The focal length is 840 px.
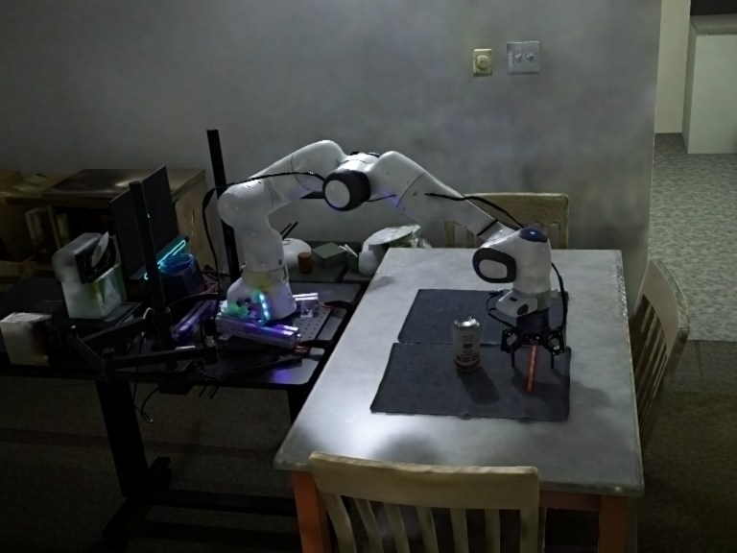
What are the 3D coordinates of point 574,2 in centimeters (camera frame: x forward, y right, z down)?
(317.4, 77.3, -103.0)

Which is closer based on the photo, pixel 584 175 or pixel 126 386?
pixel 126 386

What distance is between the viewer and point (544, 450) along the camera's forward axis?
175.0cm

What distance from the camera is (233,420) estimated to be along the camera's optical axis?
333.3cm

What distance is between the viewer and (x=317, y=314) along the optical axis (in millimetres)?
2446

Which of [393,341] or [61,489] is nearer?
[393,341]

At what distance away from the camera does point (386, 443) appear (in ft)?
5.974

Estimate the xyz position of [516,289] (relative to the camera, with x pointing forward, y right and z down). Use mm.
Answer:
(1944, 341, 30)

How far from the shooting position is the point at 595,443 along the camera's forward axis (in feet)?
5.775

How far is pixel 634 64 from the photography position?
3211 mm

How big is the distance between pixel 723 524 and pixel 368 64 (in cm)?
214.7

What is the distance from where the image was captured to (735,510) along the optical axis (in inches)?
103.66

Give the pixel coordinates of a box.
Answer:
(40, 337)

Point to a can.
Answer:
(470, 356)

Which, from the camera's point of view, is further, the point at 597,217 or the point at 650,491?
the point at 597,217

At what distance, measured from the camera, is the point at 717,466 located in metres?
2.837

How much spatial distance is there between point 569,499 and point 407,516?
1.604 feet

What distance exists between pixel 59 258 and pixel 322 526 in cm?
99.5

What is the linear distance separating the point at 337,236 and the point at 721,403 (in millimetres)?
1735
